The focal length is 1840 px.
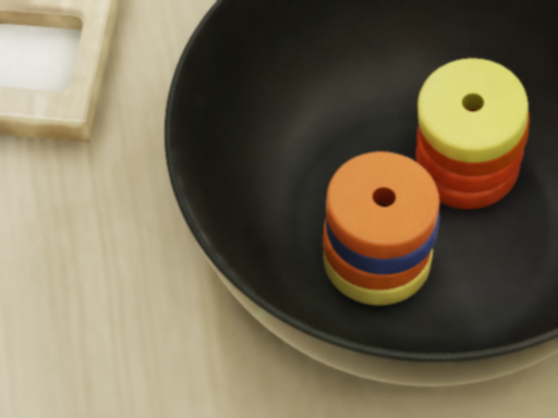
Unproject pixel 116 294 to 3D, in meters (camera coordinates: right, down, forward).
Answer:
(-0.056, 0.029, 0.633)

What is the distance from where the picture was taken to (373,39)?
0.661 metres

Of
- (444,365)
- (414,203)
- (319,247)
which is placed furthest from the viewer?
(319,247)

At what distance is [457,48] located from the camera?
0.662 metres

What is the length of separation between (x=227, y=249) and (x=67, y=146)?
0.086 metres

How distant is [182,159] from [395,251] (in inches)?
2.97

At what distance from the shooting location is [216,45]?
619 mm

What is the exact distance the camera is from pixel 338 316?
0.622m

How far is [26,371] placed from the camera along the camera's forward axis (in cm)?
61.9

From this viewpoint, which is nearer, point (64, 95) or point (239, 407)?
point (239, 407)

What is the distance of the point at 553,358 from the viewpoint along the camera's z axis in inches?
24.24

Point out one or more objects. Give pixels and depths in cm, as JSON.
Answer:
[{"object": "orange disc", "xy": [399, 238], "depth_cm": 58.7}, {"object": "red disc", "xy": [466, 200], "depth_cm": 63.4}, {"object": "yellow disc", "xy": [473, 84], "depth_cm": 61.7}]

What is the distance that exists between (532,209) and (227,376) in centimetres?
12.3

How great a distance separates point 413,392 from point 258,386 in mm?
52

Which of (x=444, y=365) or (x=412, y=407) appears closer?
(x=444, y=365)

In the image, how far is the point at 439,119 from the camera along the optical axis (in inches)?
24.07

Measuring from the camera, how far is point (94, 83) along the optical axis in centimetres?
66.1

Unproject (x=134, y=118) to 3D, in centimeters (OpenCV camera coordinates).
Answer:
(-5.3, -3.3, 67.0)
